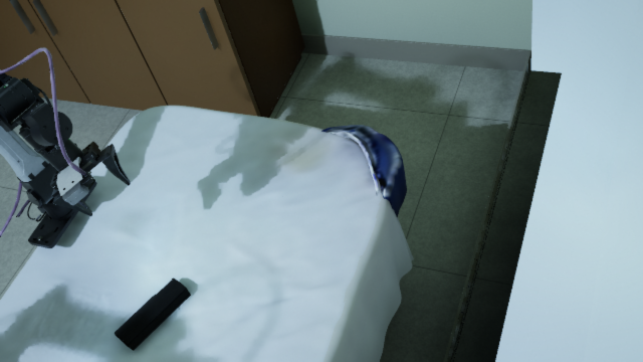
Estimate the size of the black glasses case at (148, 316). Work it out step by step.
Real size: about 16.1 cm
Opposite edges: (122, 342), (182, 284)
Apparent size = sqrt((182 - 122)^2 + (342 - 284)^2) = 83 px
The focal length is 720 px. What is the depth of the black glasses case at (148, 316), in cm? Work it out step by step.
Depth = focal length * real size / apparent size = 720 * 16.1 / 83 = 139.7 cm
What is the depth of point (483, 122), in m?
2.342
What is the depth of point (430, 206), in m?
2.165
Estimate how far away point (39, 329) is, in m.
1.518
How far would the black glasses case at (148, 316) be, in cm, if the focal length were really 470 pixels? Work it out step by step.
Depth = focal length * real size / apparent size = 470 * 16.1 / 83 = 91.2 cm
